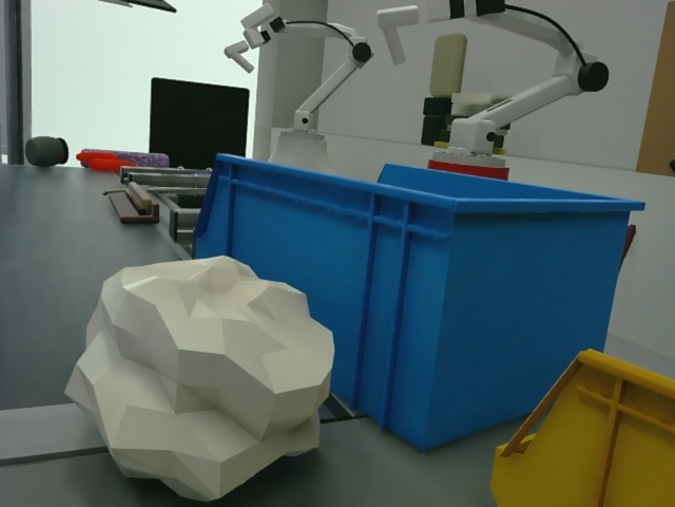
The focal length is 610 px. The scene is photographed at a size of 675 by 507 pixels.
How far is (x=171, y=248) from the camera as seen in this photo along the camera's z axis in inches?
24.24

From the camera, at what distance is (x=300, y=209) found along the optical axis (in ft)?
1.07

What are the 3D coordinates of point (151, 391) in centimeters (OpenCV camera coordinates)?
(-6.0, 4.5, 19.8)

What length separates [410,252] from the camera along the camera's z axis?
26.2 centimetres

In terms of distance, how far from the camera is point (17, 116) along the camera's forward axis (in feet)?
4.06

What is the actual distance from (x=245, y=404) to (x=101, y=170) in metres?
1.21

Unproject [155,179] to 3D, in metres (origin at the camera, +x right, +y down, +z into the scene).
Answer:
(-0.299, -0.122, 1.003)

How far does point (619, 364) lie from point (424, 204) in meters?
0.11

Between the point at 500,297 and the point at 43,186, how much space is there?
90.0 cm

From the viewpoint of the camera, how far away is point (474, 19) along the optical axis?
696 mm

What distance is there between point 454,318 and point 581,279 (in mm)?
96

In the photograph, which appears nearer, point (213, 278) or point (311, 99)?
point (213, 278)

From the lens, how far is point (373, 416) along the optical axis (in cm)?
28.7

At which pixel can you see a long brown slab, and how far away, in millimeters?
(137,211), 747 millimeters

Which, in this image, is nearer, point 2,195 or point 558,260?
point 558,260

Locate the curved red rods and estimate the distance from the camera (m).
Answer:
(103, 162), 1.273 m

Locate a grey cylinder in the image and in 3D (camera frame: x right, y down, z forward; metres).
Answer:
(44, 150), at (-0.590, -0.207, 1.231)

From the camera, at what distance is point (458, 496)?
0.769 ft

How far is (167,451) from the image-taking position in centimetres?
18.9

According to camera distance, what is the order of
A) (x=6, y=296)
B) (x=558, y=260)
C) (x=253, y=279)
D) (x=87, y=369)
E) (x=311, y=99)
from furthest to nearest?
(x=311, y=99), (x=6, y=296), (x=558, y=260), (x=253, y=279), (x=87, y=369)
